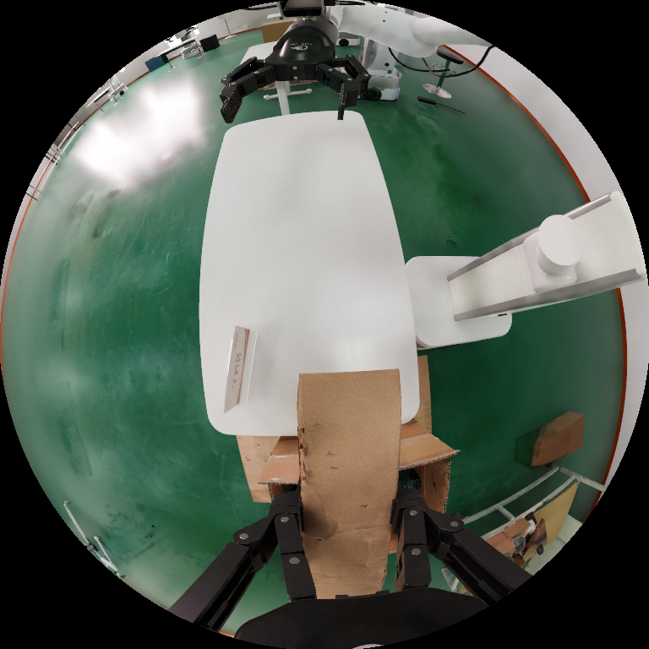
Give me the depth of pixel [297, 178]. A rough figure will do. Maybe 62cm.
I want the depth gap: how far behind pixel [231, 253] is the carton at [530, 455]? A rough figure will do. Close to 38cm.
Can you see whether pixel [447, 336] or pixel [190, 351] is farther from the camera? Pixel [190, 351], I'd say.
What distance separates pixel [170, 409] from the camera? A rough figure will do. The camera is 126cm from pixel [170, 409].
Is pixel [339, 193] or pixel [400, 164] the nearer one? The nearer one is pixel [339, 193].
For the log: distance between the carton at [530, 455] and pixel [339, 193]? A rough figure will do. That's roughly 207cm.
